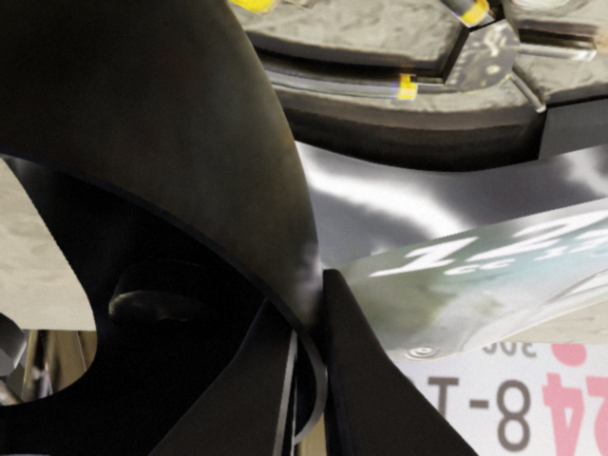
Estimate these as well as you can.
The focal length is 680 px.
**The spot at pixel (323, 254) is it farther from camera than the spot at pixel (48, 451)?
A: No
B: Yes**
B

**I'd like the distance from the camera to the spot at pixel (151, 154).
A: 9.0 cm
B: 3.5 cm
C: 5.6 cm**
A

**When you look at this photo, can you tell me which of the two, the spot at pixel (304, 180) or the spot at pixel (597, 273), is positioned farther away from the camera that took it?
A: the spot at pixel (597, 273)
B: the spot at pixel (304, 180)**
A

**what is distance of the spot at pixel (246, 390) to the camera
A: 41.6 cm
B: 19.3 cm
C: 89.9 cm
D: 8.9 cm**
D

**depth from camera for the spot at pixel (392, 199)
A: 39.1 cm
B: 80.1 cm
C: 114.6 cm
D: 56.0 cm**
A

